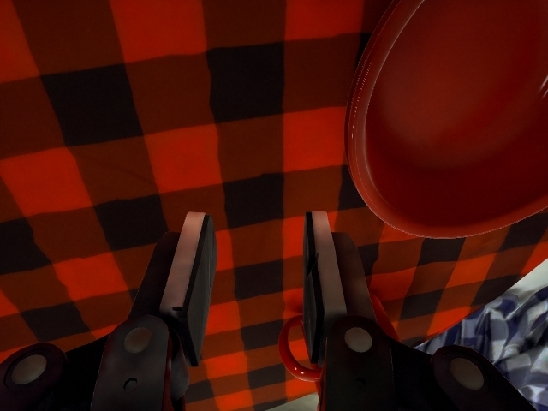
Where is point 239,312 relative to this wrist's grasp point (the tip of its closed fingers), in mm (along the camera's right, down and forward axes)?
(-26, 86, 209)

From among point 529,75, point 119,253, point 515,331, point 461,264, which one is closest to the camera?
point 529,75

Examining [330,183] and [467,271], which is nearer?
[330,183]

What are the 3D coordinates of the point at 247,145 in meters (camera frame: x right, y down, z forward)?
(-0.016, -0.037, 0.222)

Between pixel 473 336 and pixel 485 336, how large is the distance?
0.023 metres

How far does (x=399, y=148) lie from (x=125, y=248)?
0.194 metres

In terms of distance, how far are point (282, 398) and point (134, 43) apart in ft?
1.365

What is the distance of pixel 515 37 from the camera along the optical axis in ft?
0.651

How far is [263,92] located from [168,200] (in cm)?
9.2

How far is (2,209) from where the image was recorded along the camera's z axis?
0.218 meters

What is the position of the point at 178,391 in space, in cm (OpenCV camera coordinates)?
(-2.1, 4.0, 7.9)

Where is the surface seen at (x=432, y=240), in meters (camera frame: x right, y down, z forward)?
(0.134, 0.029, 0.310)

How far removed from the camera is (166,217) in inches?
9.59

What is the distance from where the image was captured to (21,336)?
28.9cm

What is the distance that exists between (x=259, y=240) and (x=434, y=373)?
0.211 metres

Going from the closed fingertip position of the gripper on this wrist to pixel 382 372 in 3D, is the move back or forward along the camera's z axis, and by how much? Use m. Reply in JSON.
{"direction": "back", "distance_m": 0.048}

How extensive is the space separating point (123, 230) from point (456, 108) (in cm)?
22.4

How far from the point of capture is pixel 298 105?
213 millimetres

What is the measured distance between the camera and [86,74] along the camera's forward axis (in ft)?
0.591

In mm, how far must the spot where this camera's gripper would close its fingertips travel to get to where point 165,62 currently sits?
118

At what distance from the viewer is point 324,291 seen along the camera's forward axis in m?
0.081

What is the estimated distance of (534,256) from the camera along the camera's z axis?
35.5cm

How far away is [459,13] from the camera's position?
0.606 feet

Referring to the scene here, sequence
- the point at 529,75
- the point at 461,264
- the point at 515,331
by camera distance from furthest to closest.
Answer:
the point at 515,331 > the point at 461,264 > the point at 529,75

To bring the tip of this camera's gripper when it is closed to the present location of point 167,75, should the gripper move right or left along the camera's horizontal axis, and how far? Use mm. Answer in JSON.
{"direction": "left", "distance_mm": 50}

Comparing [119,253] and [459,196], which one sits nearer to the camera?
[459,196]

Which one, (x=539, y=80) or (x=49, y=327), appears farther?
(x=49, y=327)
